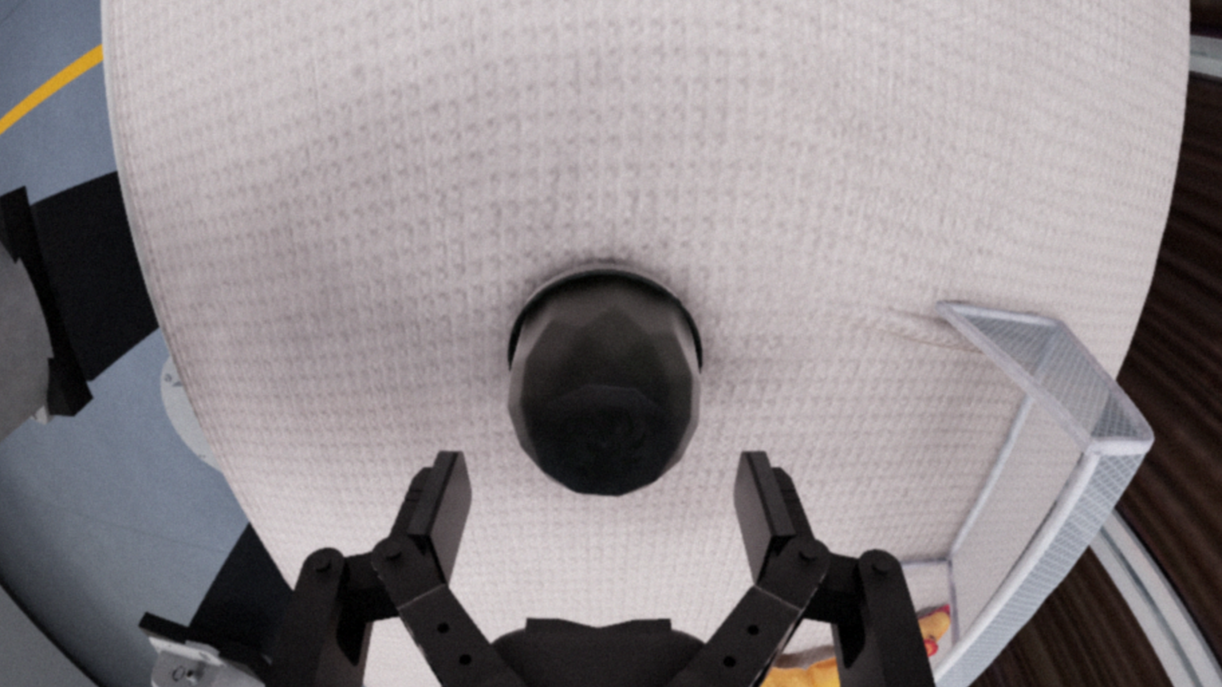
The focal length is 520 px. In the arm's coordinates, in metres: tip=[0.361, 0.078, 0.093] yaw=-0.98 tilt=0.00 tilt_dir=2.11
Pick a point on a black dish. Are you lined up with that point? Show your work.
Black dish: pixel (659, 285)
Where the gripper would land: (602, 448)
Gap right in the picture ~ 0.022 m
Gap up in the picture ~ 0.036 m
Picture right, in the arm's axes = (cos(yaw), sin(yaw)) = (cos(-0.98), sin(-0.98)) = (0.557, -0.830)
Picture up, in the arm's axes = (-sin(yaw), cos(yaw)) = (0.830, 0.557)
Move = gap right * picture right + gap up * picture up = 0.022 * (0.557, -0.830) + 0.036 * (0.830, 0.557) = (0.042, 0.002) m
New position = tip + move = (0.361, 0.078) + (0.042, 0.002) = (0.403, 0.080) m
Distance to move = sqrt(0.042**2 + 0.002**2) = 0.042 m
Lined up (within 0.02 m)? 0.042 >= 0.02, so no
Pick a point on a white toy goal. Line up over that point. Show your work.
White toy goal: pixel (1060, 447)
Where the gripper would land: (602, 448)
Gap right in the picture ~ 0.238 m
Gap up in the picture ~ -0.022 m
Picture right, in the arm's axes = (cos(yaw), sin(yaw)) = (cos(-0.98), sin(-0.98)) = (0.557, -0.830)
Picture up, in the arm's axes = (-sin(yaw), cos(yaw)) = (0.830, 0.557)
Move = gap right * picture right + gap up * picture up = 0.238 * (0.557, -0.830) + (-0.022) * (0.830, 0.557) = (0.114, -0.210) m
New position = tip + move = (0.361, 0.078) + (0.114, -0.210) = (0.475, -0.132) m
Distance to move = sqrt(0.114**2 + (-0.210)**2) = 0.239 m
Lined up already (within 0.02 m)? 0.239 >= 0.02, so no
